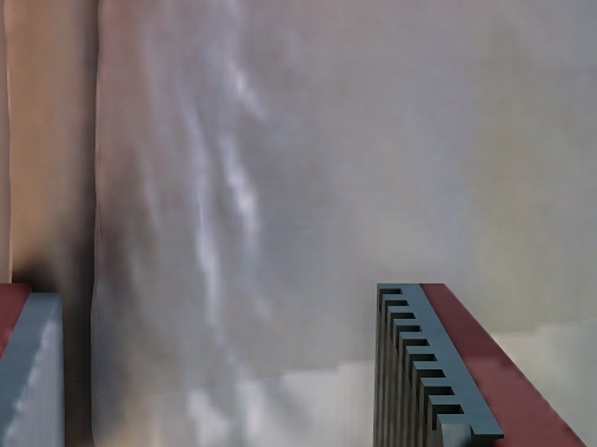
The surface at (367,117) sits 15.1 cm from the camera.
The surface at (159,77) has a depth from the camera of 13.3 cm.
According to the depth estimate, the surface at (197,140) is 13.6 cm from the camera.
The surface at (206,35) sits 13.6 cm from the camera.
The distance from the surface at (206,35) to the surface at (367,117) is 2.4 cm.
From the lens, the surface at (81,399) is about 14.0 cm away.
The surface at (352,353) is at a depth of 15.3 cm.
